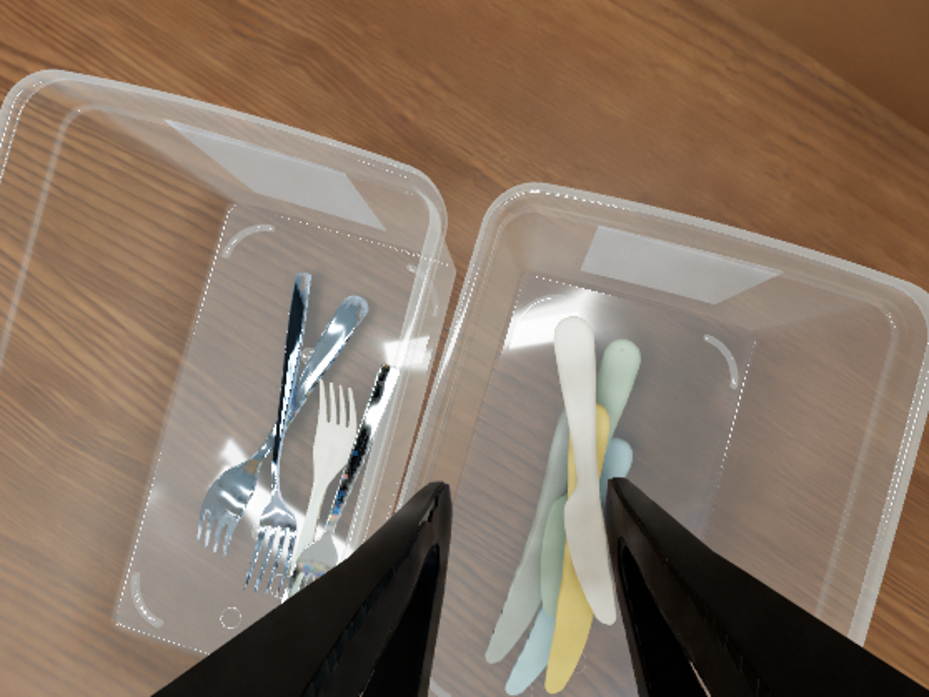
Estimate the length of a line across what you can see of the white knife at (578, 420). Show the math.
Physical size ~ 16.5 cm
Edges: (570, 316), (593, 611)
Size in pixels = sqrt((593 - 570)**2 + (611 - 316)**2) = 296 px
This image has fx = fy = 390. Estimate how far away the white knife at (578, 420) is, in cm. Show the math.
Depth = focal length * physical size / size in pixels = 390 * 16.5 / 296 = 21.7 cm
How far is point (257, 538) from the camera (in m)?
0.247
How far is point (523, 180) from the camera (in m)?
0.249
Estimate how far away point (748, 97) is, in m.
0.246
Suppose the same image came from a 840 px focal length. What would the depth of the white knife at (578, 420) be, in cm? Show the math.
Depth = focal length * physical size / size in pixels = 840 * 16.5 / 296 = 46.8 cm
